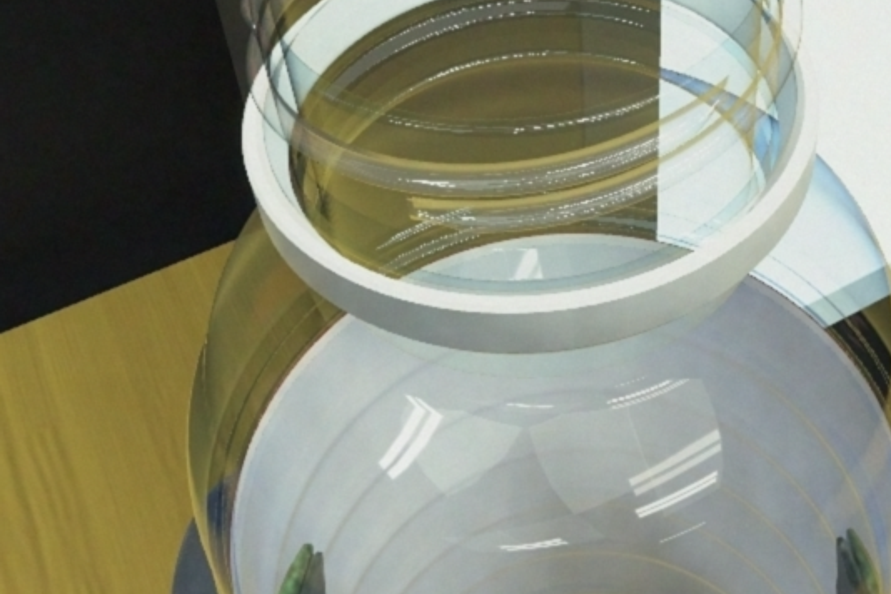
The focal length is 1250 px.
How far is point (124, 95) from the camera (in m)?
0.74
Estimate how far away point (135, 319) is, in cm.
75.4
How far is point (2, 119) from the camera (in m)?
0.70
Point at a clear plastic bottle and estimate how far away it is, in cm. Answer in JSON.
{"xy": [538, 109], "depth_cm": 13.1}
